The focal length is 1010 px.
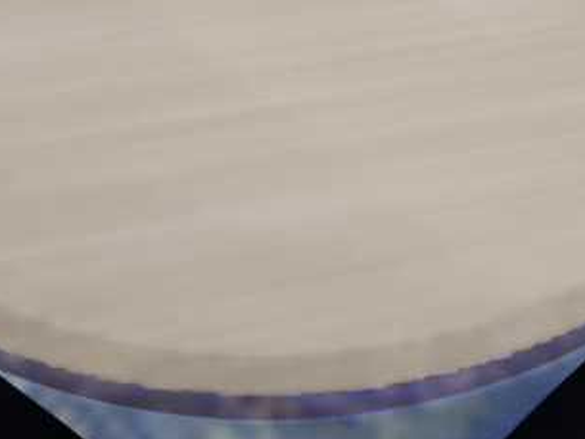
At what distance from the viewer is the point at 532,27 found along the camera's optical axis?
0.283ft

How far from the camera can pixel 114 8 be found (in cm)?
8.9

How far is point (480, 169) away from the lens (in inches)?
3.09

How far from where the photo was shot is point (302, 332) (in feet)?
0.234

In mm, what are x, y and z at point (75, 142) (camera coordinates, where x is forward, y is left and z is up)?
(81, 17, 6)

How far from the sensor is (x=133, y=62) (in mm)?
85

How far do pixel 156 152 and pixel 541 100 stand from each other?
0.031m

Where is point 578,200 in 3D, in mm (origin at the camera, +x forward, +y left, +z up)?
(77, -22, 1)

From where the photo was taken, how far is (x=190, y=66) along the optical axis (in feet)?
0.279

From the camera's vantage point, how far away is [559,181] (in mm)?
78

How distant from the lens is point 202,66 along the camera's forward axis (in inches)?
3.34

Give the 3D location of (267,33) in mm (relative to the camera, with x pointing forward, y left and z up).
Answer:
(87, 2, 16)

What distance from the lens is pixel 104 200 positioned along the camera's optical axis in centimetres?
7.8
